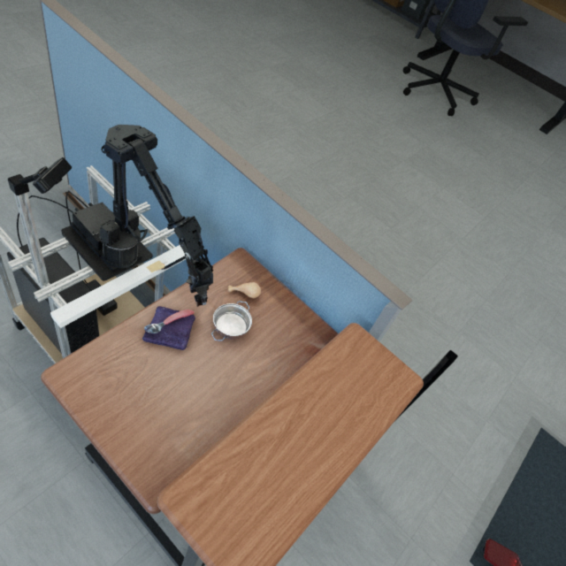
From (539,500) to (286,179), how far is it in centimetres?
188.3

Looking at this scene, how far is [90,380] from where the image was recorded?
1.047 meters

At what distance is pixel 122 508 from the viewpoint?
1454 millimetres

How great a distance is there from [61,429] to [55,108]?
72.14 inches

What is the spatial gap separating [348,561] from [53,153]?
7.234 feet

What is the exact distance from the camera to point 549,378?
215.8cm

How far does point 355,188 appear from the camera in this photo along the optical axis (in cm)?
272.9

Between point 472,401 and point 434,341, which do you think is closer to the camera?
point 472,401

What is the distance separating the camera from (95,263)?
1.221m

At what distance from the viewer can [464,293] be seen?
2388 millimetres

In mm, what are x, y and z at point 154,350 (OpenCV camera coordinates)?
(-305, 160, 1127)

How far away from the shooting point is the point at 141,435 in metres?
0.997

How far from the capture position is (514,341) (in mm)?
2254

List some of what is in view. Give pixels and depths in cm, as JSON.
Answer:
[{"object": "purple cloth", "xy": [175, 329], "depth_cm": 115.7}, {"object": "silver pot", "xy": [227, 324], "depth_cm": 121.6}, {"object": "red handled spoon", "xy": [156, 329], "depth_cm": 114.4}]

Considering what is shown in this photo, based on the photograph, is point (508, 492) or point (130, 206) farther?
point (508, 492)

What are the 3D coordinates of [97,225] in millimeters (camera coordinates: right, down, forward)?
(-479, -147, 1229)

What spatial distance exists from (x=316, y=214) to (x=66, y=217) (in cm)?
120.7

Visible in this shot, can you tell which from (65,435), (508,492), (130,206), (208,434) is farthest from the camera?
(508,492)
